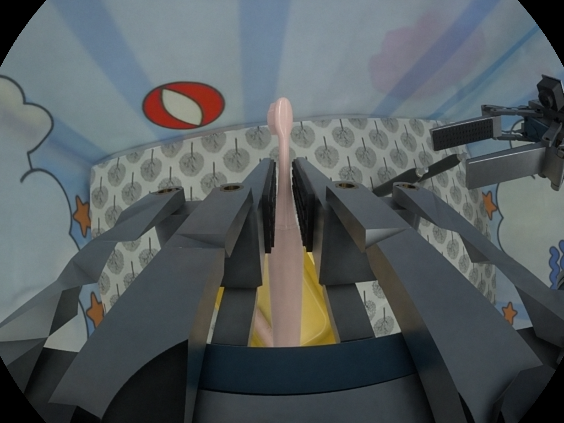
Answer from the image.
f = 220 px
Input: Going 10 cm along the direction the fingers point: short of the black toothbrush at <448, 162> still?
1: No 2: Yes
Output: 2
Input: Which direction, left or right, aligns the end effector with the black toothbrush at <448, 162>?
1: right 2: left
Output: 1
